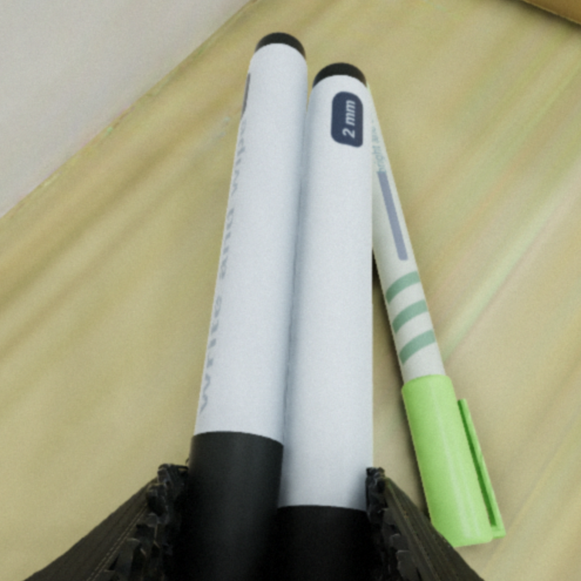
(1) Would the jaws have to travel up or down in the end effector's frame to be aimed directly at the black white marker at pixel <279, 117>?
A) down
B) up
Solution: B)
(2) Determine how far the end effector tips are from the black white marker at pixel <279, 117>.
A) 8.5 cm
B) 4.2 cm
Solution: A)
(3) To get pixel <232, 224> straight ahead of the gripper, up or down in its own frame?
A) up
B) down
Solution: A)
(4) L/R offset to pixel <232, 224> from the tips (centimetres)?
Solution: left 1.1 cm
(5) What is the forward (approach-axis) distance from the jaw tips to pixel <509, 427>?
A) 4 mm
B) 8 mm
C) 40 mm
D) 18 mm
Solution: C)
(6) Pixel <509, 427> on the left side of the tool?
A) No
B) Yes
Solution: A)
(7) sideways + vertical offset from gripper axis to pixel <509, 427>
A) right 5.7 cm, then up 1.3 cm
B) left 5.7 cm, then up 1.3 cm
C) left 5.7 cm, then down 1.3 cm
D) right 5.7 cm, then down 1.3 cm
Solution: D)
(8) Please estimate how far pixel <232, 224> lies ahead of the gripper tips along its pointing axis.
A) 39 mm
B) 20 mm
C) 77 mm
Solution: A)
